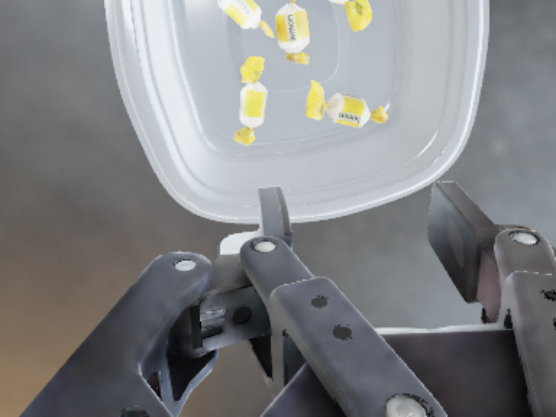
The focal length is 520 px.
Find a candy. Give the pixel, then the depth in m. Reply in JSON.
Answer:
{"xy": [246, 16], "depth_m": 0.266}

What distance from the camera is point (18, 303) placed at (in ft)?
1.159

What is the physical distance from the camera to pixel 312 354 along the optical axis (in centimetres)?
8.3

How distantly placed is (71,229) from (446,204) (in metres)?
0.257

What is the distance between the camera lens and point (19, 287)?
1.141 ft

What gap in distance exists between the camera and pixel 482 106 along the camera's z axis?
0.316 metres

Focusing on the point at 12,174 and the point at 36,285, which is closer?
the point at 12,174

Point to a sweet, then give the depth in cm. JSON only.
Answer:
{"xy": [355, 18], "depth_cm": 27.5}

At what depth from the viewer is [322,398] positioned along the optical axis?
3.15 inches

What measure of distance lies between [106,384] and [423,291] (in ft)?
1.067

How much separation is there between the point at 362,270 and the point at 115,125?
0.623ft

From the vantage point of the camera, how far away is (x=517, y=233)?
12.3 cm

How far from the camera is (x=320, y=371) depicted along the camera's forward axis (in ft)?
0.266

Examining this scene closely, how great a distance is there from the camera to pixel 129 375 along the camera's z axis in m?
0.082

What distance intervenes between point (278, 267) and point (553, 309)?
0.172 feet

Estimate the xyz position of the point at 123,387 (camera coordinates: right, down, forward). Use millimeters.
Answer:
(-24, 27, 79)

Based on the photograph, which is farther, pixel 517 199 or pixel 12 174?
pixel 517 199

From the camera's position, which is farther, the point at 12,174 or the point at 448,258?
the point at 12,174

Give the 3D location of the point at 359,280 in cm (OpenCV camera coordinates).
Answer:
(5.8, 5.1, 36.6)
